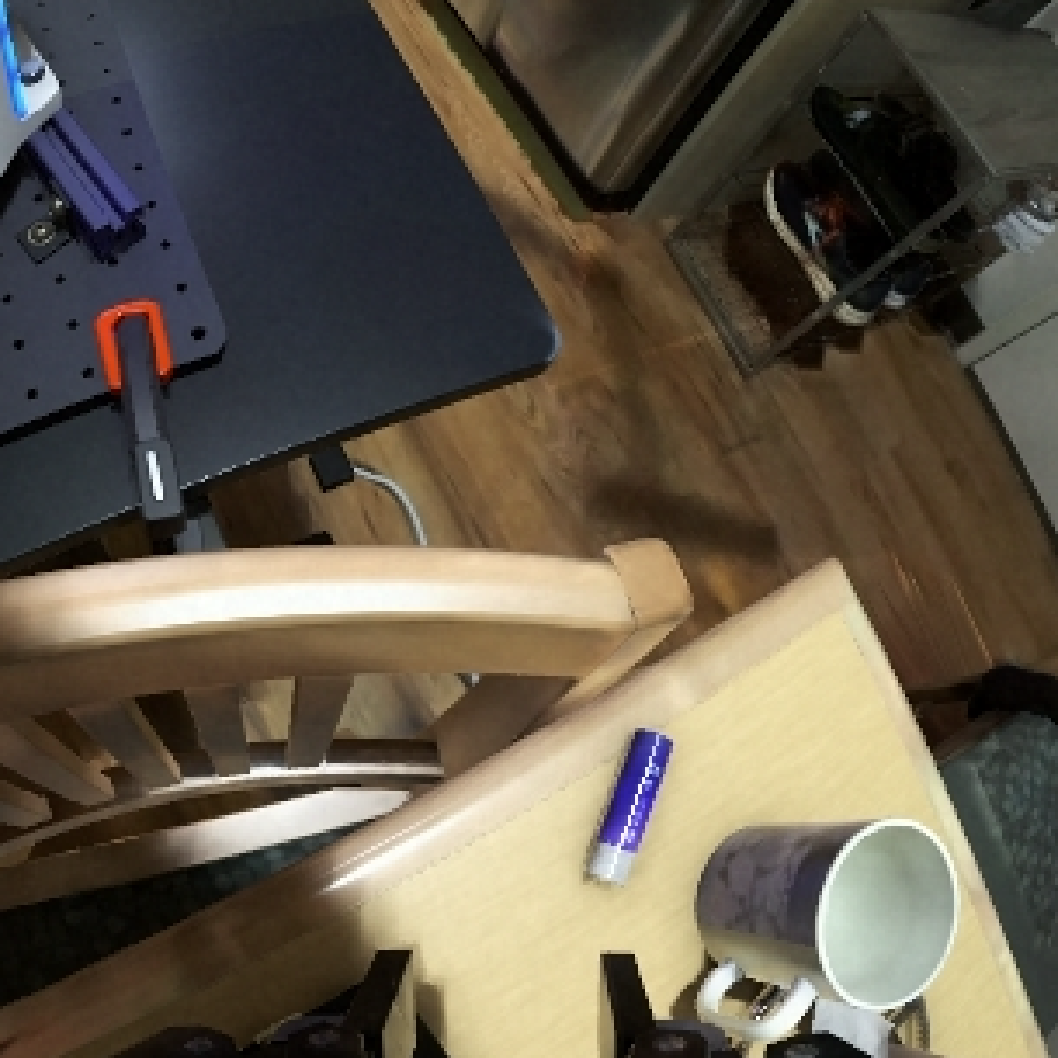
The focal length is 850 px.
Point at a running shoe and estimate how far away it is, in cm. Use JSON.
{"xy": [799, 199], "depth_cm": 121.8}
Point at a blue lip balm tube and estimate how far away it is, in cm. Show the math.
Position in the image: (643, 757)
Opposite edges: (620, 833), (656, 732)
Apparent size = sqrt((656 - 620)^2 + (833 - 732)^2) = 107 px
Physical size ≈ 4.6 cm
Distance = focal length * physical size / apparent size = 850 * 4.6 / 107 = 36.5 cm
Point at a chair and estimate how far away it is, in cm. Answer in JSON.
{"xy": [459, 601], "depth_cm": 25.6}
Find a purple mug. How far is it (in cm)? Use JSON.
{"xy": [896, 900], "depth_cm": 33.3}
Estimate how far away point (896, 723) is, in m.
0.43
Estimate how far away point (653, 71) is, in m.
1.03
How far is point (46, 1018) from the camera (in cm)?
26.6
